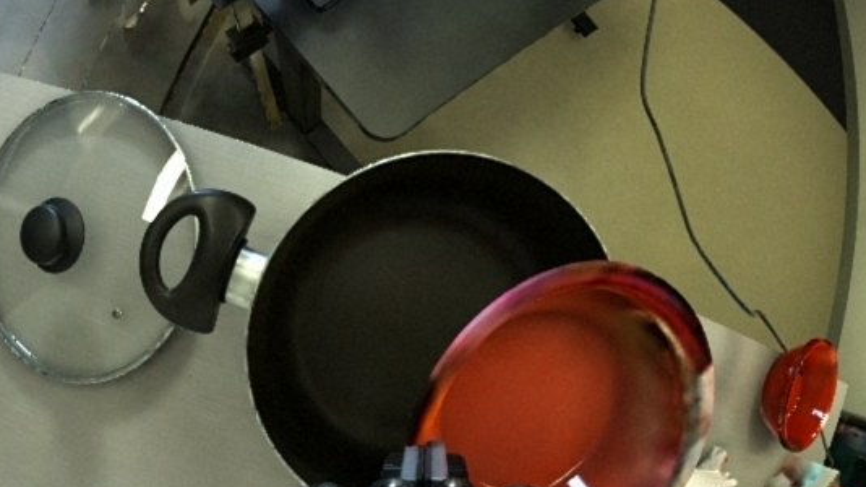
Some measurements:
Q: Please say distance from gripper finger tip until the glass lid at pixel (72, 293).
A: 30.3 cm
